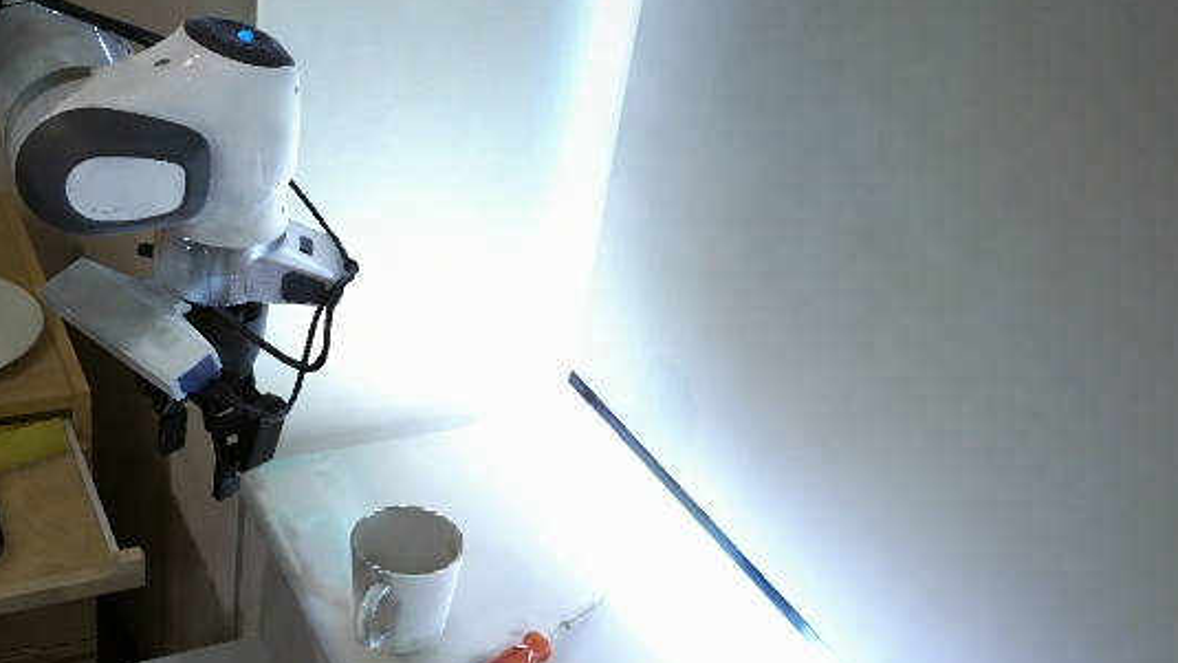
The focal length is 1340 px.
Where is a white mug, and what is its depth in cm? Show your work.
Pixel: (401, 615)
Opposite edges: (407, 507), (407, 656)
Apparent span = 656 - 507 = 149 px
Real span ≈ 12.7 cm
Distance from the camera = focal length * real span / apparent span = 1340 * 12.7 / 149 = 114.2 cm
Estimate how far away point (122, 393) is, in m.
1.879
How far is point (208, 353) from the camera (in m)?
0.842
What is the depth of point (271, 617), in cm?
135.2
